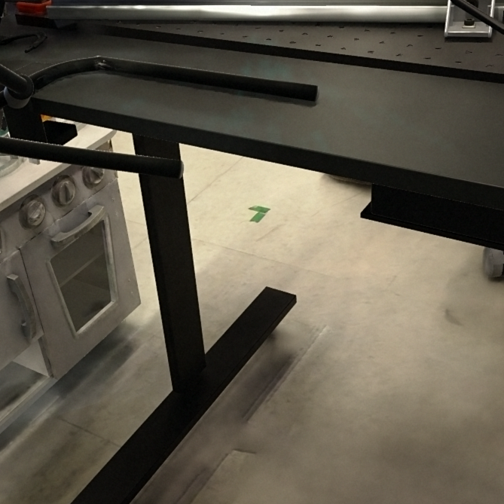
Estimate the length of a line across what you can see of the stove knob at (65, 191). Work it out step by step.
Actual size ≈ 4.0 cm
Edges: (62, 204), (68, 180)
Size in pixels = √((68 - 62)² + (204 - 180)²) = 25 px
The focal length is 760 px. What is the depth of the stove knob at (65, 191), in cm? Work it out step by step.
Depth = focal length · actual size / size in pixels = 760 · 4.0 / 25 = 121.6 cm
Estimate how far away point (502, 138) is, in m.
0.53
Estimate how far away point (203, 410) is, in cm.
127.5
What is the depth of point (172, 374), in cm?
126.1
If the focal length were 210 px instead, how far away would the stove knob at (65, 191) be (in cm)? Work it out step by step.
Depth = focal length · actual size / size in pixels = 210 · 4.0 / 25 = 33.6 cm
